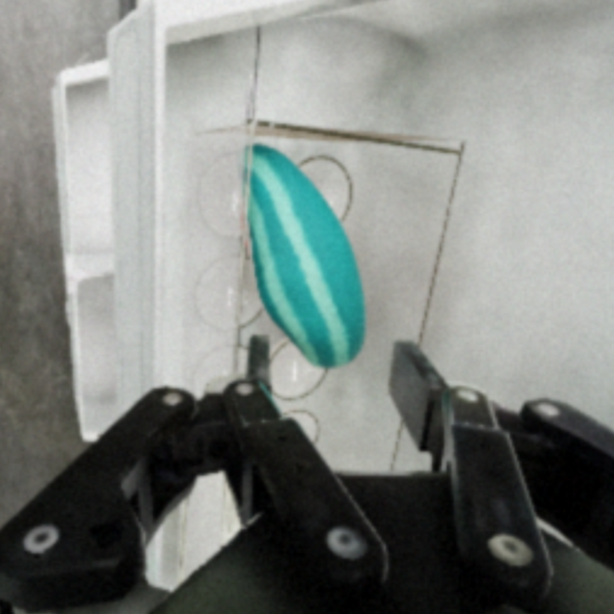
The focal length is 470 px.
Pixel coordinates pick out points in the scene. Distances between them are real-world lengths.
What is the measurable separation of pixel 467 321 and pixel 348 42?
0.162 meters

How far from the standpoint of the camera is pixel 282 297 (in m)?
0.207

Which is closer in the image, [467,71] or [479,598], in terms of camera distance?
[479,598]

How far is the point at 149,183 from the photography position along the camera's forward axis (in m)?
0.156

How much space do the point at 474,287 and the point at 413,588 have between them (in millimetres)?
207

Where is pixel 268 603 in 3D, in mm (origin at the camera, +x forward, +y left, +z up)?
(70, 6, -43)

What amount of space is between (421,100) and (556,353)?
0.154 m

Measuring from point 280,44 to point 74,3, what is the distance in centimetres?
122.6

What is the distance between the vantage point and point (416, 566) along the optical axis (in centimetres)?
7.9

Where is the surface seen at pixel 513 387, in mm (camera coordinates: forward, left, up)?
(248, -99, -39)

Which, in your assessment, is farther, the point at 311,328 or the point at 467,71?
the point at 467,71

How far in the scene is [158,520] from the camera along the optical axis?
0.109 meters

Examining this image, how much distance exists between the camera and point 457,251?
0.269 m

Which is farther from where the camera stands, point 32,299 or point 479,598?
point 32,299

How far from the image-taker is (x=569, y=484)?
5.19 inches

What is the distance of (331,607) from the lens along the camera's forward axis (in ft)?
0.230

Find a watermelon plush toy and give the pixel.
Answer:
[307, 297]

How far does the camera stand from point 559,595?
0.077 meters
